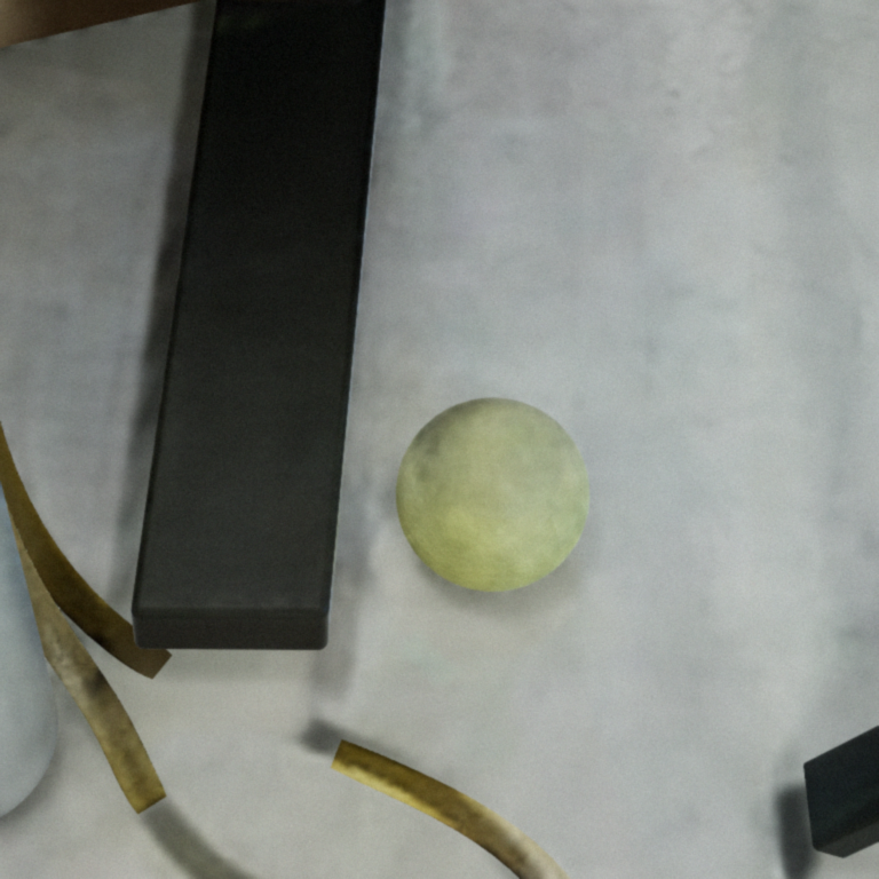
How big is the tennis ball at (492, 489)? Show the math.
Real size ≈ 6.4 cm
Edges: (492, 397), (492, 591)
Size in the image = 591 - 397 = 194 px
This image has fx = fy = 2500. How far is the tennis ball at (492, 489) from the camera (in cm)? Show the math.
Distance from the camera = focal length × real size / size in the image = 2500 × 6.4 / 194 = 82.5 cm
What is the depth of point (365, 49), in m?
0.911
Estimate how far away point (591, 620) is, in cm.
84.9
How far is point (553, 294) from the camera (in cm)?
91.9
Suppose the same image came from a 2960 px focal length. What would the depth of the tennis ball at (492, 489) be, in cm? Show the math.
Distance from the camera = focal length × real size / size in the image = 2960 × 6.4 / 194 = 97.6 cm
